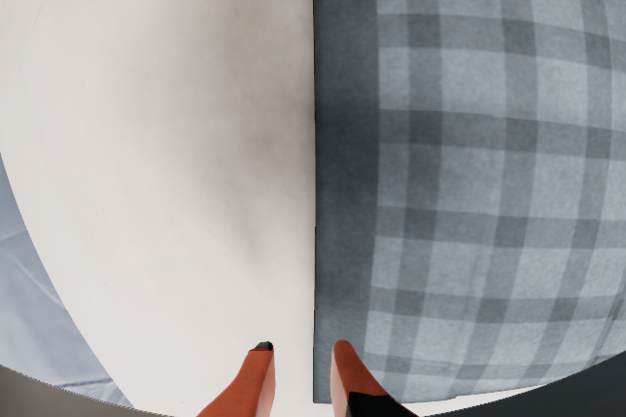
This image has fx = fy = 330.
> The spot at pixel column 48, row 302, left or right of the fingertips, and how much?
Left: 32.0cm.
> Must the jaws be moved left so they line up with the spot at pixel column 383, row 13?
No.
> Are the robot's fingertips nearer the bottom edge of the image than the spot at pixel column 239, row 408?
No.
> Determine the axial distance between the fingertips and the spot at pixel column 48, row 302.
16.9cm.
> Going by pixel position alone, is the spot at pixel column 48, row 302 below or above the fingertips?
Above.
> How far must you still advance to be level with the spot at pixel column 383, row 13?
2.3cm.
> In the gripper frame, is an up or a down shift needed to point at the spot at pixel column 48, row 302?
Down.
